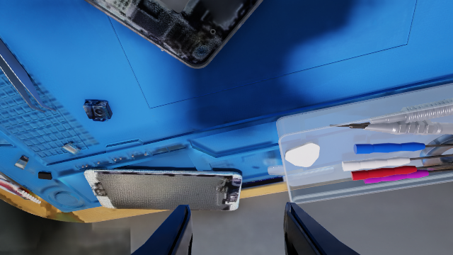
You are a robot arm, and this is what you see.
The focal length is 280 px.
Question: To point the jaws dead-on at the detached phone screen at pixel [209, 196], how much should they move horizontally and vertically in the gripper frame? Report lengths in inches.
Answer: Aligning the claw with the detached phone screen at pixel [209, 196] in the gripper's own frame takes 0.9 in to the left and 4.2 in down.

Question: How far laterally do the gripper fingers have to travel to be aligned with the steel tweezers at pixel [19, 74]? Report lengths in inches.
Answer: Looks like 5.6 in to the left.

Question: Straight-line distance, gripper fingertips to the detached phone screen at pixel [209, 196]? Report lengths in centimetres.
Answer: approx 18.2 cm

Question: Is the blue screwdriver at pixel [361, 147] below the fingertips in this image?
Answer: No.

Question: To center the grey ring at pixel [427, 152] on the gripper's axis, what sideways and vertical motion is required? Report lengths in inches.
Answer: In gripper coordinates, pointing the fingers straight at the grey ring at pixel [427, 152] calls for a shift of 6.5 in to the right and 1.4 in down.

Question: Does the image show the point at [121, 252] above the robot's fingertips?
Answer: No.

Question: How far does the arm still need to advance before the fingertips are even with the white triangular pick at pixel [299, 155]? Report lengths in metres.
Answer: Around 0.120 m to go.

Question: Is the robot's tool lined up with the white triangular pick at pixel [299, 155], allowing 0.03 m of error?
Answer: no

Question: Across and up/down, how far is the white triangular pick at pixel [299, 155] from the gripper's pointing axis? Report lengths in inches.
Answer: In the tool frame, pointing the fingers straight at the white triangular pick at pixel [299, 155] calls for a shift of 2.3 in to the right and 1.6 in down.

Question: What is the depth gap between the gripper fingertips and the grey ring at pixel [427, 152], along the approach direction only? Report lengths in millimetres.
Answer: The grey ring at pixel [427, 152] is 116 mm ahead.

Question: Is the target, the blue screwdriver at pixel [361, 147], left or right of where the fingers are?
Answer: It's right for the blue screwdriver at pixel [361, 147].

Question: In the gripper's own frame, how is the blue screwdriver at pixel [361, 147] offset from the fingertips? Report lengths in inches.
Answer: The TCP reaches the blue screwdriver at pixel [361, 147] after a tool-frame translation of 4.2 in to the right, 1.1 in down and 4.4 in forward.

